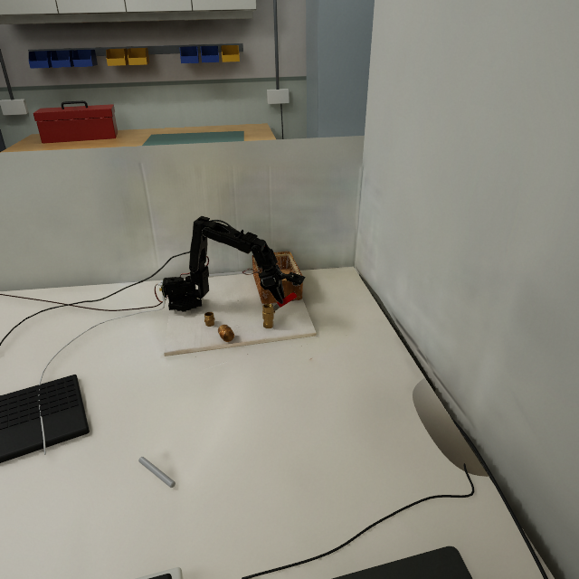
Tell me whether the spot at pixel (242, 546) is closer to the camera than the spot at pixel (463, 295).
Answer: yes
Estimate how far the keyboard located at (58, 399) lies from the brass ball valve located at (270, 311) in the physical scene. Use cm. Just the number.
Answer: 52.2
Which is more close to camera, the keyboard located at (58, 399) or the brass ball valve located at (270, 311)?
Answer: keyboard
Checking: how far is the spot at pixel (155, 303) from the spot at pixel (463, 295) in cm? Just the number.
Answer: 87.3
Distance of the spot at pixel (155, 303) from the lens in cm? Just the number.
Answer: 143.7
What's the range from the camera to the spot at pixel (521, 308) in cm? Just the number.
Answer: 79.5
